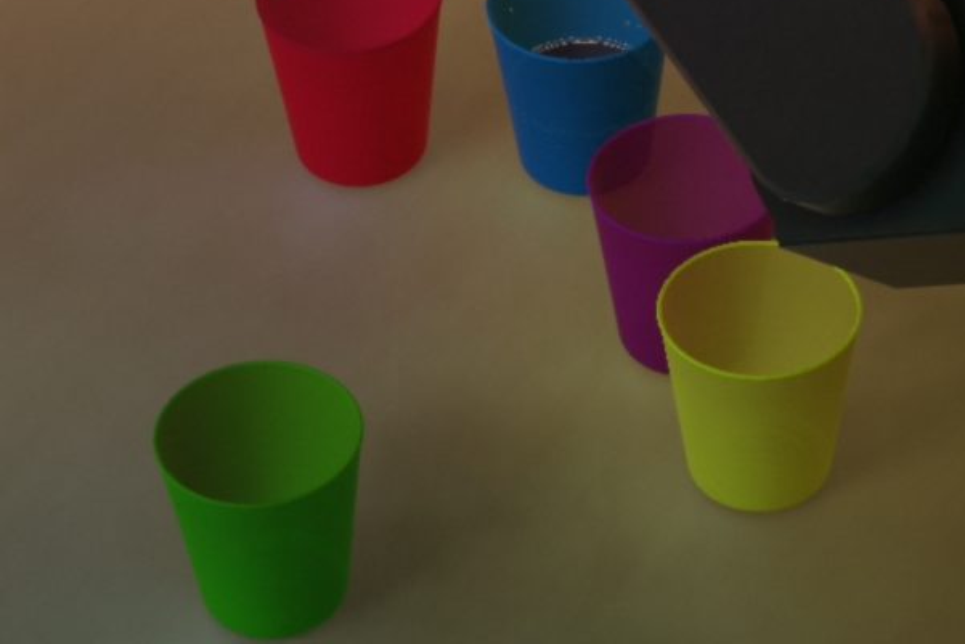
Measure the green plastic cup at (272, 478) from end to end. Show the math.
Real size ≈ 10.1 cm
Edges: (234, 364), (321, 622)
Size in pixels = √((321 − 234)² + (622 − 364)²) = 272 px
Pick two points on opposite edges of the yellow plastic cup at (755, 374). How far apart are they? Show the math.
Real size ≈ 6.9 cm
Edges: (666, 356), (844, 393)
Size in pixels = √((844 − 666)² + (393 − 356)²) = 182 px
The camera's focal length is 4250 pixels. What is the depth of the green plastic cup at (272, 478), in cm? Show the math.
Depth = focal length × real size / size in pixels = 4250 × 10.1 / 272 = 157.8 cm
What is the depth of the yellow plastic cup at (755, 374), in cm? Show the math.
Depth = focal length × real size / size in pixels = 4250 × 6.9 / 182 = 161.1 cm
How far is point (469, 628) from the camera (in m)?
1.581
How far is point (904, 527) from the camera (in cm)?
161.4
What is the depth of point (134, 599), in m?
1.596
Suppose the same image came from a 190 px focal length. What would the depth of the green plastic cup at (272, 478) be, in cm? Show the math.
Depth = focal length × real size / size in pixels = 190 × 10.1 / 272 = 7.1 cm
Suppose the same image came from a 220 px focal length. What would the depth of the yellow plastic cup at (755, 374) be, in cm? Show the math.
Depth = focal length × real size / size in pixels = 220 × 6.9 / 182 = 8.3 cm
